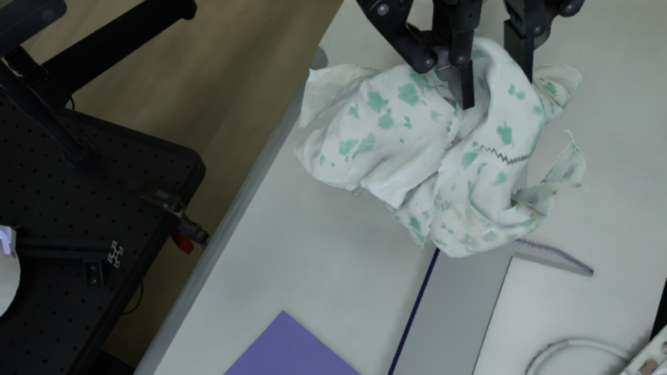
<question>Say how far the white towel at (371, 117) is from pixel (518, 87).</question>
<answer>10.6 centimetres</answer>
<question>Pixel (342, 190): how much farther than the white towel at (371, 117)?</question>
<answer>52.6 centimetres</answer>
<question>hey which is further back, pixel (518, 87) or pixel (258, 293)</question>
<answer>pixel (258, 293)</answer>
<question>Which has more distance from the camera: pixel (401, 121) or pixel (336, 35)?</question>
<answer>pixel (336, 35)</answer>
<question>Checking: how far is pixel (46, 194) from my camera right now?</question>
<answer>102.2 centimetres</answer>
<question>Between pixel (9, 191) and pixel (336, 35), what's the distance?</question>
<answer>57.7 centimetres</answer>
